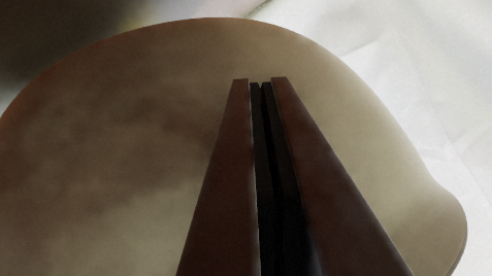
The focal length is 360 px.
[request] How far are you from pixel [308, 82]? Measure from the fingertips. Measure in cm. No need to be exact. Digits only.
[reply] 3
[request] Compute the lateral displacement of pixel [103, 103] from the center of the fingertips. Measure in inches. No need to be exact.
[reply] 2 to the left
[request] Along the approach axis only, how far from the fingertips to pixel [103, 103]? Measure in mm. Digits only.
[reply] 16
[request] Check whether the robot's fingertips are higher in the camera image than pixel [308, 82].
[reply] no
